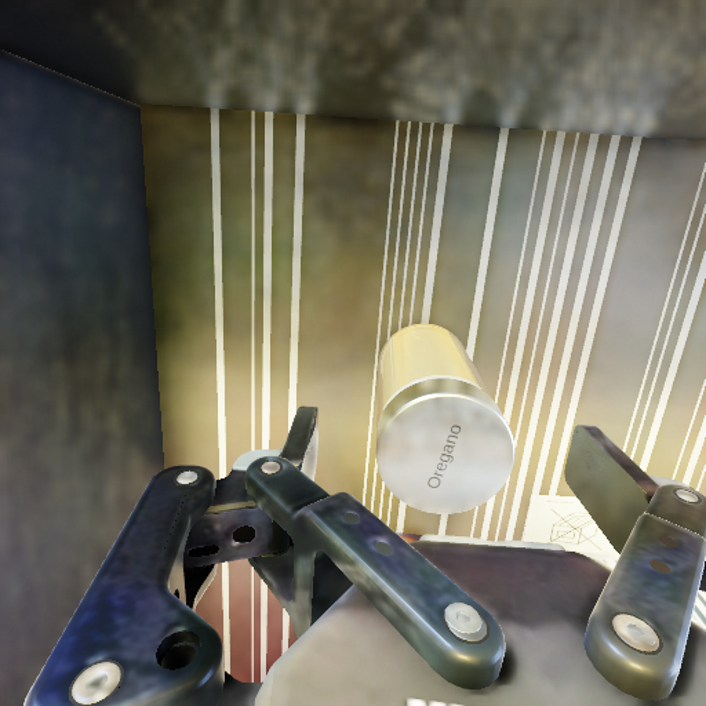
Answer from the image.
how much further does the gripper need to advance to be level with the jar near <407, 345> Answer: 3.3 cm
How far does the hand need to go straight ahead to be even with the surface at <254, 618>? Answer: 7.1 cm
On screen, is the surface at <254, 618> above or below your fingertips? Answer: below
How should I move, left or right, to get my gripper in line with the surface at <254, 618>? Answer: left
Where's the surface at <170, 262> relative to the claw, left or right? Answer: left
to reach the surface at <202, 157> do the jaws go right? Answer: no
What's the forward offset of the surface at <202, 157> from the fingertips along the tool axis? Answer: 7.0 cm
